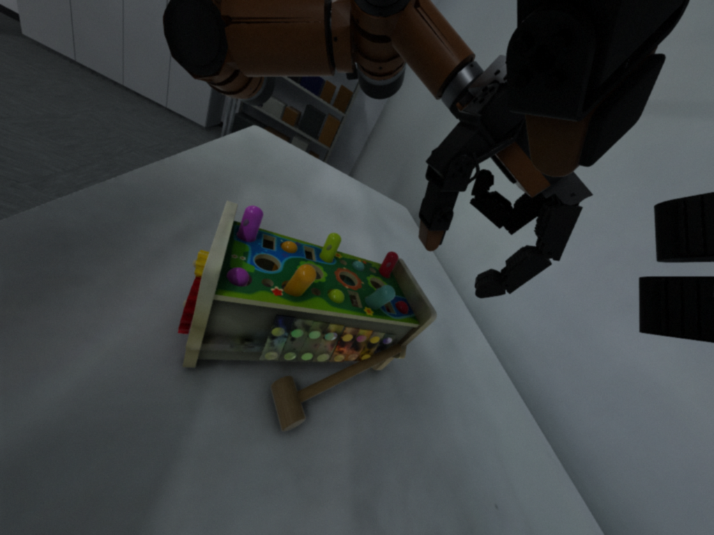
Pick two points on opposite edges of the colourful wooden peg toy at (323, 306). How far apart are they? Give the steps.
True size ≈ 24.5 cm
Edge pixels: (193, 281), (428, 326)
Size in the image = √((428 − 193)² + (326 − 281)²) = 239 px
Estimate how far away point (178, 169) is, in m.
0.482
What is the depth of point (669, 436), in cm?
34.7
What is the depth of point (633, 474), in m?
0.363
